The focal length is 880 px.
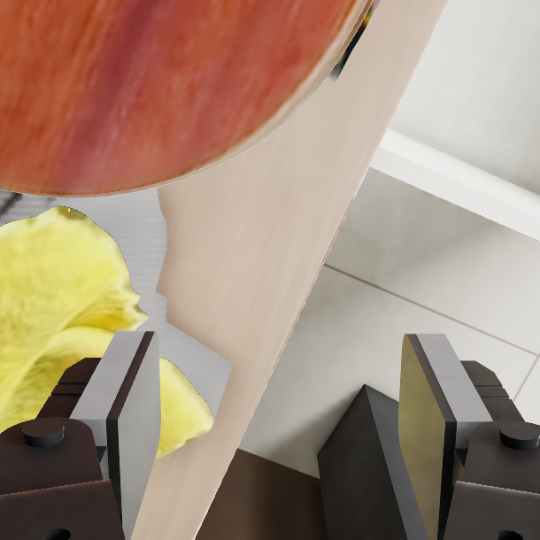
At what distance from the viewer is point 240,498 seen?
48.22 inches

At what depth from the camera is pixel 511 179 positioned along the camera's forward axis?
49.7 cm

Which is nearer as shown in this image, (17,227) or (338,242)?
(17,227)

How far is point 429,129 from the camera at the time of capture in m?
0.49

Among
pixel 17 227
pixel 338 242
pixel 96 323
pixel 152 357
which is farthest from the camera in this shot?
pixel 338 242

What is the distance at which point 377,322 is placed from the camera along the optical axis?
1.30 m

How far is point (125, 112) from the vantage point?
0.19 meters

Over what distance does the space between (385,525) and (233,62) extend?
2.983 ft

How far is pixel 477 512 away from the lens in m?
0.09

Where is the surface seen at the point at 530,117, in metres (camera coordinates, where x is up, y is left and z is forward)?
(0.086, -0.146, 0.487)

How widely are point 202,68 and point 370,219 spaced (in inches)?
42.22

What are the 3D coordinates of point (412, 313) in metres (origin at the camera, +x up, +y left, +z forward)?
(-0.065, -0.212, 1.297)

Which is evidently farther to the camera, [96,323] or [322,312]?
[322,312]

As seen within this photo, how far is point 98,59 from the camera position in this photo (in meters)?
0.19

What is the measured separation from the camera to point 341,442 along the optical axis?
129.5 cm

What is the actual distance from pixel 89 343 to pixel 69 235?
0.153 ft

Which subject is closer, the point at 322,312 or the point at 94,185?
the point at 94,185

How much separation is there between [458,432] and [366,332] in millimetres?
1193

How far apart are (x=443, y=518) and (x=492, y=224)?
117.5cm

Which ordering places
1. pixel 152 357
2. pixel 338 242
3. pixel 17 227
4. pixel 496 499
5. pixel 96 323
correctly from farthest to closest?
pixel 338 242 → pixel 96 323 → pixel 17 227 → pixel 152 357 → pixel 496 499

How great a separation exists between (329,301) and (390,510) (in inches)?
14.00

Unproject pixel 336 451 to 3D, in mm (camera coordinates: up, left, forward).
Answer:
(-268, -99, 1292)

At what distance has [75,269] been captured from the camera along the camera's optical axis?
276mm
